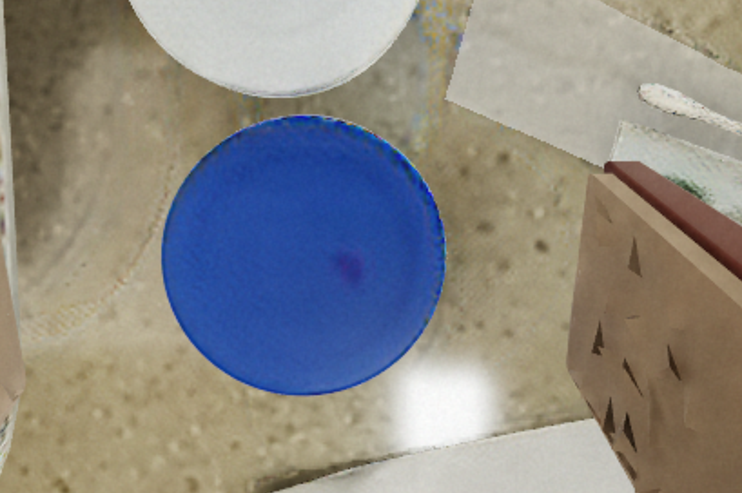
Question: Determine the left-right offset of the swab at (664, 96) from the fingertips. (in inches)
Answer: 2.9 in to the right

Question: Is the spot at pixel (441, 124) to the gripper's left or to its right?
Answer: right

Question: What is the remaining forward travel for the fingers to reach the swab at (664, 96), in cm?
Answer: 7.8 cm

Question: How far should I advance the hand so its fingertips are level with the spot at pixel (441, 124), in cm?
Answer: 8.1 cm

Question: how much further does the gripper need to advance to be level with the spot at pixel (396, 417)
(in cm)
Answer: 6.5 cm

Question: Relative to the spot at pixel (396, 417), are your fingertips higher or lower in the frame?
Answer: higher

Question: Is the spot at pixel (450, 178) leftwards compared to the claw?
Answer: no

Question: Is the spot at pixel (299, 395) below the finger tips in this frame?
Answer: yes

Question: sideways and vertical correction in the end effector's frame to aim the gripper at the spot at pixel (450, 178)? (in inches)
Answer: 1.2 in to the right, 0.7 in down

